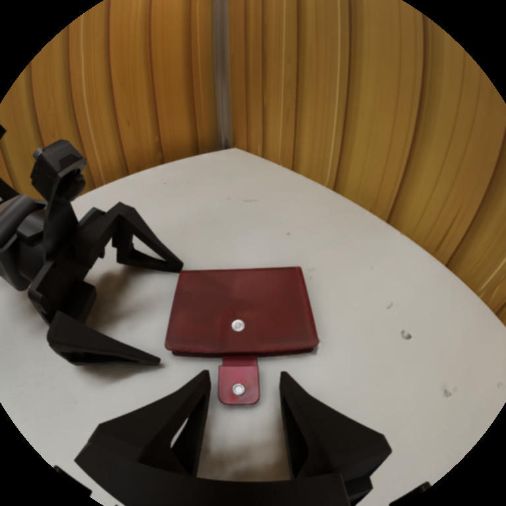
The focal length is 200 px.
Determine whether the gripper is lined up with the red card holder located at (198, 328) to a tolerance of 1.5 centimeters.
no

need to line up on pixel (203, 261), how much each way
4.7 centimeters left and 4.8 centimeters up to line up with pixel (203, 261).

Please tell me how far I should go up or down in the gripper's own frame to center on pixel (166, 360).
In the end effector's frame, the vertical correction needed to align with pixel (166, 360) is 1.1 centimeters down.

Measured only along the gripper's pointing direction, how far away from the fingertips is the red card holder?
3.3 centimeters more.

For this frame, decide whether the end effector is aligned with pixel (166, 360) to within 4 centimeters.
no

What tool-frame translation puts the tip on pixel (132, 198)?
23.0 centimeters left, 14.1 centimeters up and 25.7 centimeters forward, relative to the hand.

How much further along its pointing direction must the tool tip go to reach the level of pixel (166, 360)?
About 2.5 centimeters, forward only.

